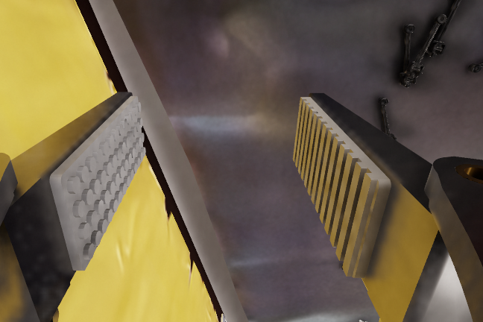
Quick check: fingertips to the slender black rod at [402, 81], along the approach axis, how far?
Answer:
6.9 inches
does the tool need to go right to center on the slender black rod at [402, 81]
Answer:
Yep
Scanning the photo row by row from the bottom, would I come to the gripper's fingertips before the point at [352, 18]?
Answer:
Yep
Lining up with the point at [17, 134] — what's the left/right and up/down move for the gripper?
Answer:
4.2 inches to the left / 0.9 inches down
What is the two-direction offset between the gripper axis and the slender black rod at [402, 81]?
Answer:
6.1 inches to the right / 0.8 inches down
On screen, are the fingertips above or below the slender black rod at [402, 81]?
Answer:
Below
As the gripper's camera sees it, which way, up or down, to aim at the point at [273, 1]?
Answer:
Up
